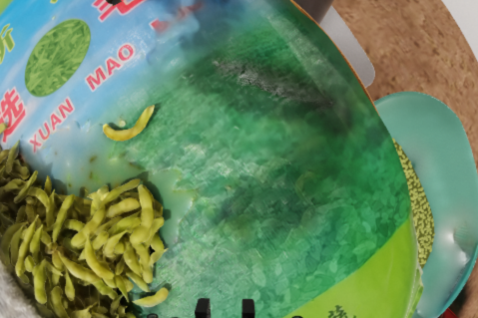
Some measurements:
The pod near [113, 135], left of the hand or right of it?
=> Relative to my fingers, the pod near [113, 135] is on my left.
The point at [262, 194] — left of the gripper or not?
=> No
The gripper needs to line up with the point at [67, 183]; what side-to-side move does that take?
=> I need to move sideways to line up with the point at [67, 183], and the move is 180 millimeters to the left.
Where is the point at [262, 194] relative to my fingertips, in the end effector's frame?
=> Measured from the fingertips in the gripper's frame, the point at [262, 194] lies 32 millimeters to the right, 70 millimeters up and 83 millimeters forward.
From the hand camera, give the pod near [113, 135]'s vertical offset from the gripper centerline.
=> In the wrist view, the vertical jog that puts the tool tip in line with the pod near [113, 135] is 129 millimeters up.
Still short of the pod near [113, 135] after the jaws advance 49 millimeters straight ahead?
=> Yes
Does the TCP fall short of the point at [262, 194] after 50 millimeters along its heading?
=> Yes
